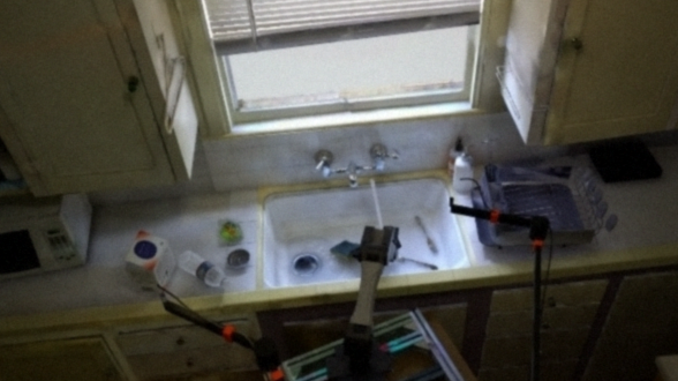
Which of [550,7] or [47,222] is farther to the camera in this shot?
[47,222]

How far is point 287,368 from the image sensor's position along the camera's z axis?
1.91 meters

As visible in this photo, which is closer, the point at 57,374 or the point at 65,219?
the point at 65,219

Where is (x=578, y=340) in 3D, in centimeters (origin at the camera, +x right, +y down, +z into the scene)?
(92.1, 57.5, 236.8)

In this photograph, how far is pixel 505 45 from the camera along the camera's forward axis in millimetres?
2135

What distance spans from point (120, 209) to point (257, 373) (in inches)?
32.34

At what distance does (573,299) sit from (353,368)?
87.4 cm

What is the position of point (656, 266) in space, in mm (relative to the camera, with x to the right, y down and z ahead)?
(1089, 259, 2111)

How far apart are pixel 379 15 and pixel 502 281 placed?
965 mm

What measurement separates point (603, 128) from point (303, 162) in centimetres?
107.1

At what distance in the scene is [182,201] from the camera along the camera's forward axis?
8.014 feet

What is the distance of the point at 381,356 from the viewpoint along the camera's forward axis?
1.88 meters

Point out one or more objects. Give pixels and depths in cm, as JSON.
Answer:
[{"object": "cabinet door", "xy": [631, 80], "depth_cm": 188.9}, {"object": "dish rack", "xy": [559, 196], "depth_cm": 229.1}]

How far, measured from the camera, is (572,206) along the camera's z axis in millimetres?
2210

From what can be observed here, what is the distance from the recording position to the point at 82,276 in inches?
86.34

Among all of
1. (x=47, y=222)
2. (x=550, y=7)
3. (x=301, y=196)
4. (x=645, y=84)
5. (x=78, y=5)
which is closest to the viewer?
(x=78, y=5)

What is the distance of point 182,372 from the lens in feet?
7.58

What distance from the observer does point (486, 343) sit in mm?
2330
